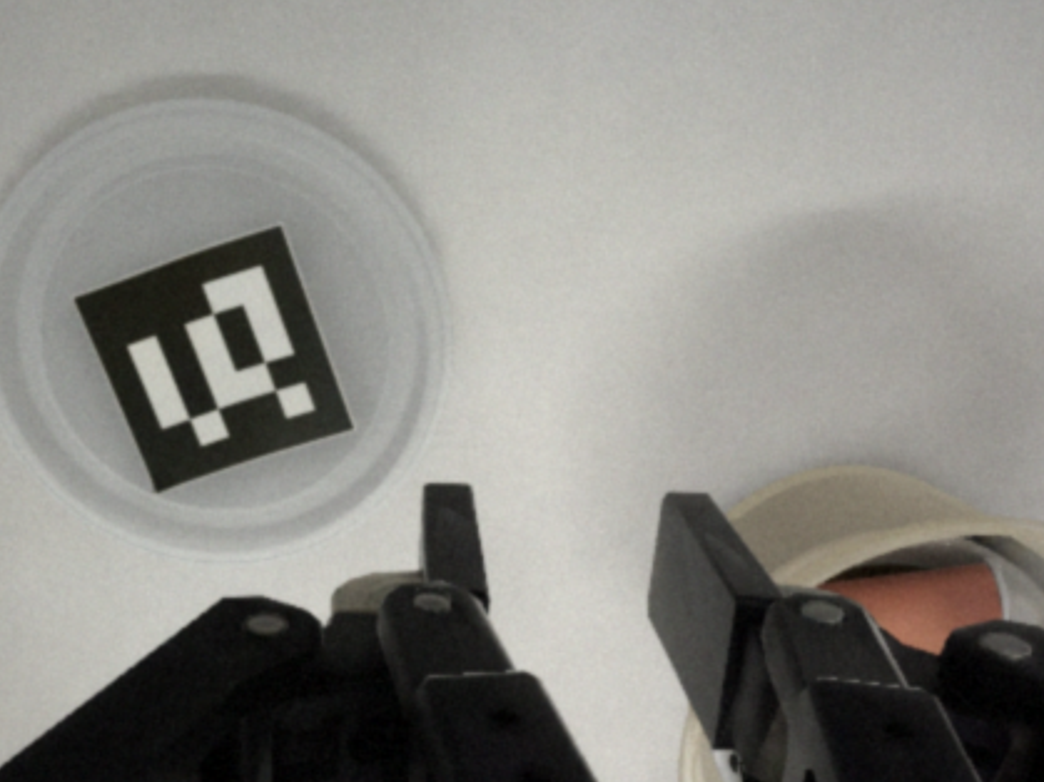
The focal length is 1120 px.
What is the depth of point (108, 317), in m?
0.28
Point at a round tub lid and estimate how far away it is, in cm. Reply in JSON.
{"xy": [145, 257], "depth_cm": 27.7}
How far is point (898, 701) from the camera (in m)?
0.10
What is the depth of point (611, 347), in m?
0.29
